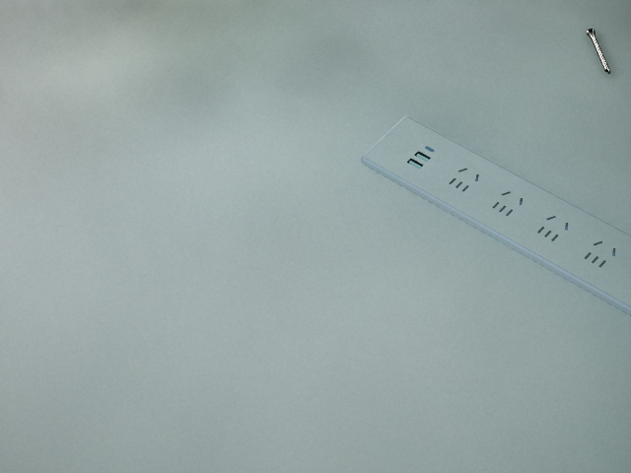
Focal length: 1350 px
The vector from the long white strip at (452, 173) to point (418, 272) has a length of 9.5 centimetres.
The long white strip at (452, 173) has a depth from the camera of 104.7 centimetres.
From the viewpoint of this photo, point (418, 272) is 99.6 centimetres away.
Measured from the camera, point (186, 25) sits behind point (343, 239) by 17.6 centimetres.
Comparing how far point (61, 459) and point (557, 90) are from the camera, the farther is point (557, 90).
